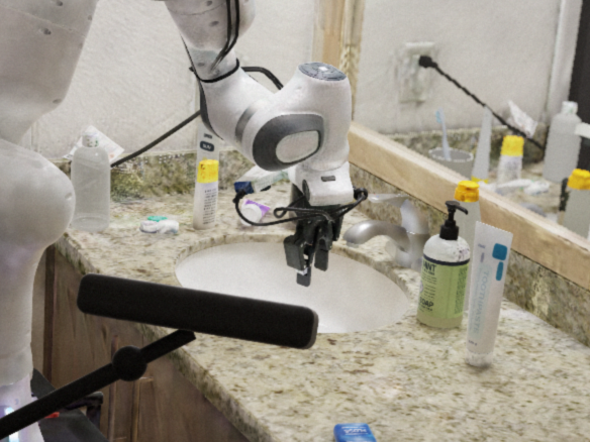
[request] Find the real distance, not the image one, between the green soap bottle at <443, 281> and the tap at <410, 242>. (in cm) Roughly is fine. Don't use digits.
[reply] twenty-five centimetres
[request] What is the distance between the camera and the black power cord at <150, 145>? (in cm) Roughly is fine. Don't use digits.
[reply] two hundred twenty-nine centimetres
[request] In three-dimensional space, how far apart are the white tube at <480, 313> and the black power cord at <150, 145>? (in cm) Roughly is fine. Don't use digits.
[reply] seventy-five centimetres
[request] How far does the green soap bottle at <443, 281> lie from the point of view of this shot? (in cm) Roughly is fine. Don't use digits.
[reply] one hundred ninety centimetres
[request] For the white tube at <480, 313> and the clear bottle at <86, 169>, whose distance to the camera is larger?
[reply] the clear bottle
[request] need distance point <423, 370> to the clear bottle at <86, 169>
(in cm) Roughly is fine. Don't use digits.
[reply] seventy centimetres
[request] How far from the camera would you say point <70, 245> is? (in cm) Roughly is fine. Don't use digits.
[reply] two hundred fifteen centimetres
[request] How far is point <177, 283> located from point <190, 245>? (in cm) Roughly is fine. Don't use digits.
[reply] seventeen centimetres
